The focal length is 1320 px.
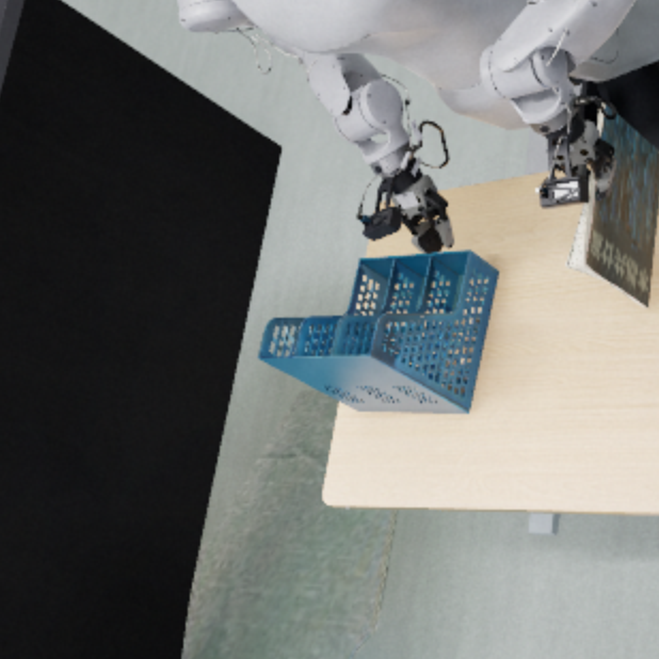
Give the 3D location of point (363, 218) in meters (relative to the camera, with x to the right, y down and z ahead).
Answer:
(0.053, -0.172, 2.088)

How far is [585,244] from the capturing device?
1.947 meters

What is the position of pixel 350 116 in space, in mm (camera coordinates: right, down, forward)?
(33, -331, 2099)

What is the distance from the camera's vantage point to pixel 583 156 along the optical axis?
1922 mm

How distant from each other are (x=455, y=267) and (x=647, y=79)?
0.572 metres

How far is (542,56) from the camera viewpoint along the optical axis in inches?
70.64

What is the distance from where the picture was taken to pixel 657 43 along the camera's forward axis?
235.6cm

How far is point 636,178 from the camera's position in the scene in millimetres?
2067

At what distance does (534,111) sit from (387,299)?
1.826ft

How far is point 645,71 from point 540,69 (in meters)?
0.814

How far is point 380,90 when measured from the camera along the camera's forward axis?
2083 millimetres

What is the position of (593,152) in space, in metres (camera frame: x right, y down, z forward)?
(0.377, -0.251, 1.910)

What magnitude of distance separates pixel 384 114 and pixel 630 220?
41.1cm

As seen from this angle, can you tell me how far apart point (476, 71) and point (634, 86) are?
0.619 m

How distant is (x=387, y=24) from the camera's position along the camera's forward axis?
186.7 cm

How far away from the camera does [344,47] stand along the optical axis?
196.5 centimetres

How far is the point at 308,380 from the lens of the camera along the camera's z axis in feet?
7.478
